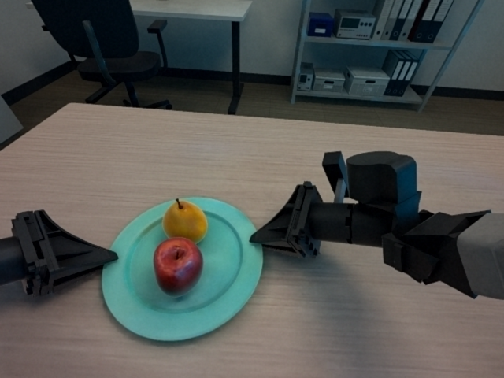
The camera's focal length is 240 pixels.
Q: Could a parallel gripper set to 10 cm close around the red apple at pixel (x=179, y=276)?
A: Yes.
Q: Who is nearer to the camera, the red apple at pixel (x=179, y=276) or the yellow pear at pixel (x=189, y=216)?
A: red apple
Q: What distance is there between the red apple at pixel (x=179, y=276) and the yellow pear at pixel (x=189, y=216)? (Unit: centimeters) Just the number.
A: 8.9
